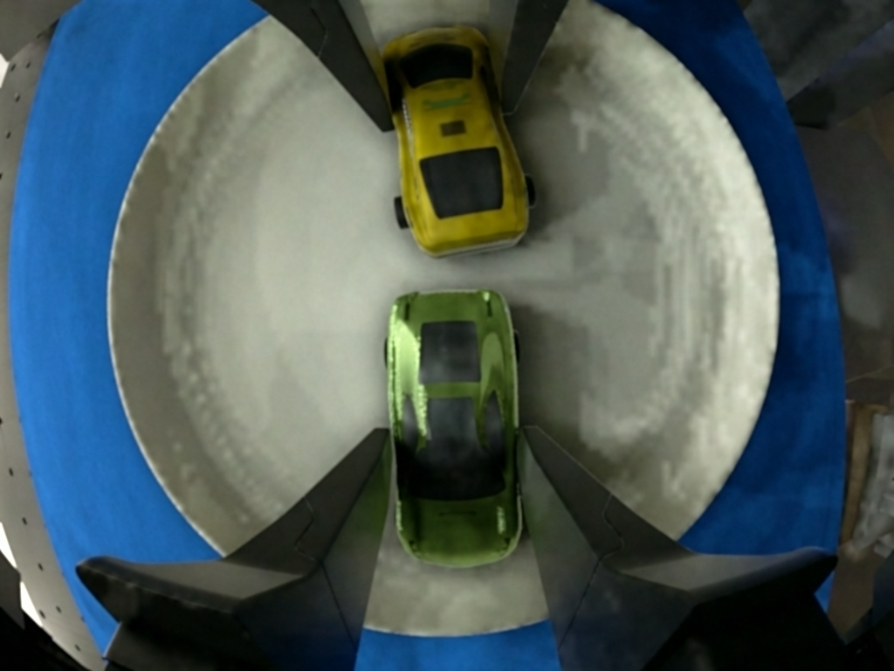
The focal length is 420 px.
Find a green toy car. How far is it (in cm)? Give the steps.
Position in the image: (457, 479)
Edges: (392, 431), (517, 425)
Size in pixels = √((517 - 392)² + (431 - 425)²) = 125 px
Actual size ≈ 3.1 cm
Depth = focal length × actual size / size in pixels = 420 × 3.1 / 125 = 10.4 cm
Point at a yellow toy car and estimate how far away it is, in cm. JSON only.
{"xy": [443, 157], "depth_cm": 9.8}
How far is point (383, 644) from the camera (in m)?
0.123
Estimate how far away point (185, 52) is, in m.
0.128
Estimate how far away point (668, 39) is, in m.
0.118
